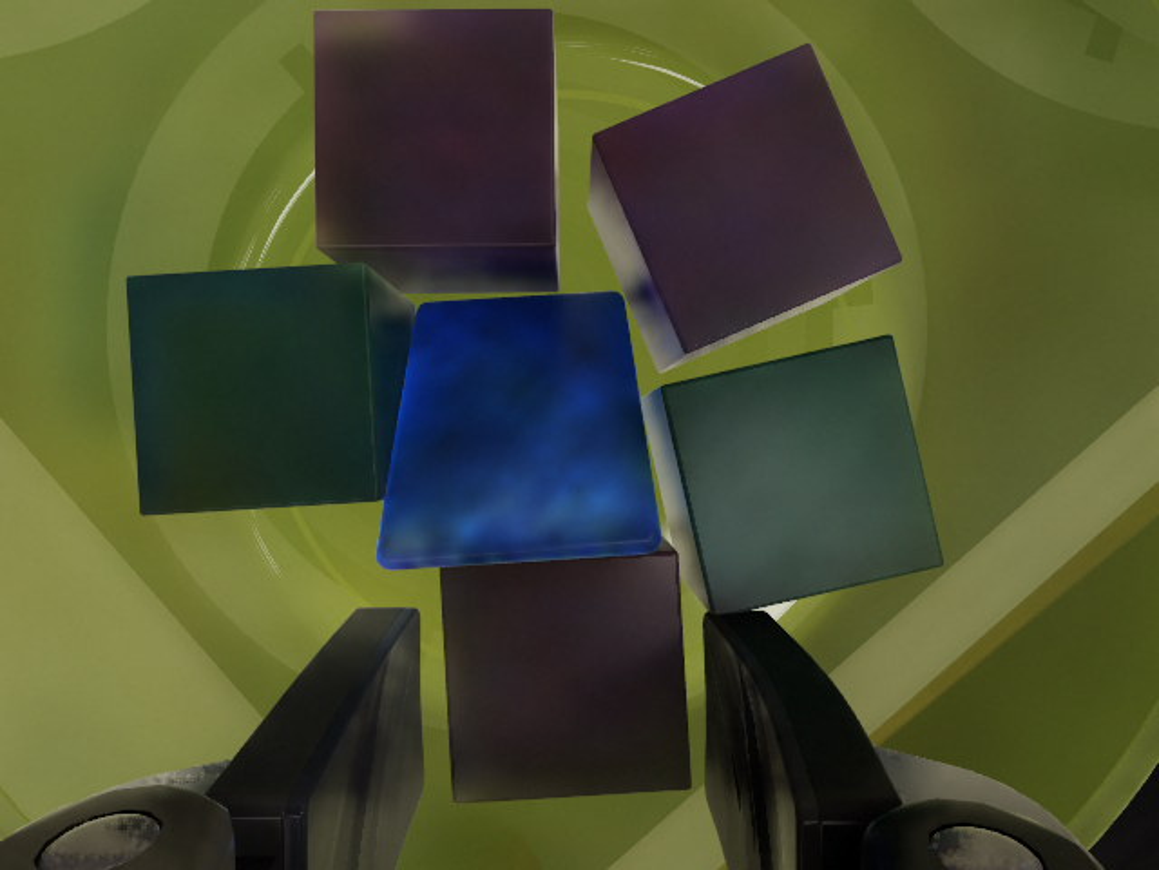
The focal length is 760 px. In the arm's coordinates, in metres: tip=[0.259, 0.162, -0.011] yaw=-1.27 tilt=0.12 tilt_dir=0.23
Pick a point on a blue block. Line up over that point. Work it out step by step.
Blue block: at (553, 412)
Spot straight below the gripper: (565, 646)
Offset right in the image ≈ -0.002 m
Offset up in the image ≈ 0.032 m
Image right, in the arm's axes = (cos(yaw), sin(yaw)) = (cos(-1.27), sin(-1.27)) = (0.296, -0.955)
Image up, in the arm's axes = (-sin(yaw), cos(yaw)) = (0.955, 0.296)
Move = offset right × image right + offset up × image up = -0.002 × (0.296, -0.955) + 0.032 × (0.955, 0.296) = (0.030, 0.011) m
New position = tip + move = (0.259, 0.162) + (0.030, 0.011) = (0.289, 0.173) m
Length of the move = √(0.030² + 0.011²) = 0.032 m
Lined up before moving (within 0.02 m)? 0.032 ≥ 0.02, so no
